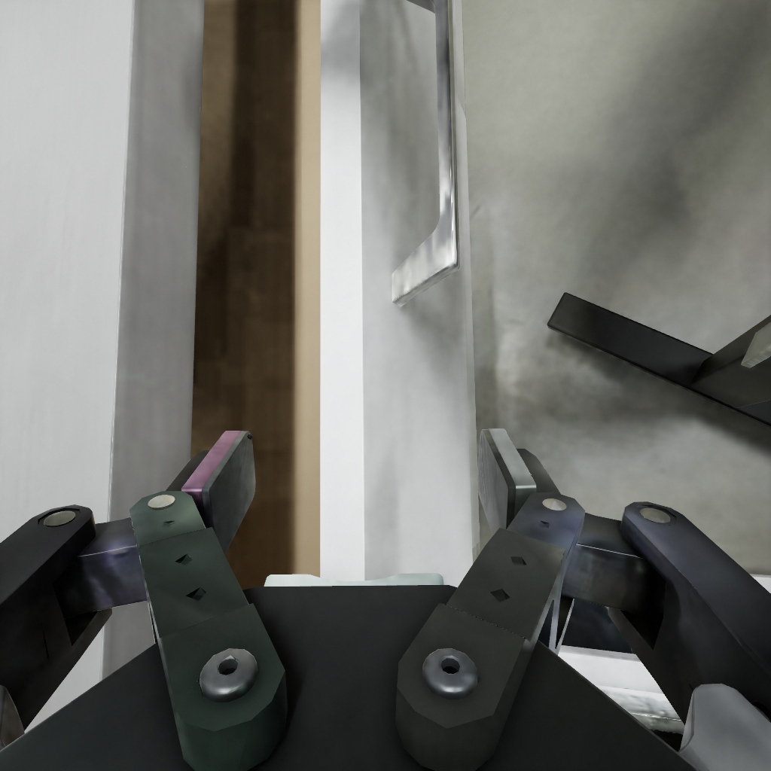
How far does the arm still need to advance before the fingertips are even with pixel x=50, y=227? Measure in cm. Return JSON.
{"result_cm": 6.2}
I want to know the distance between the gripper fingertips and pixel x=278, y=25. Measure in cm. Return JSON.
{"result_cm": 42.7}
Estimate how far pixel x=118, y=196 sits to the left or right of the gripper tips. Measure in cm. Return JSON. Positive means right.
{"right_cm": -9.2}
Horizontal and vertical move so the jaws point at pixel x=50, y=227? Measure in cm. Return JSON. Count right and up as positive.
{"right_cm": -12.5, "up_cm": 6.5}
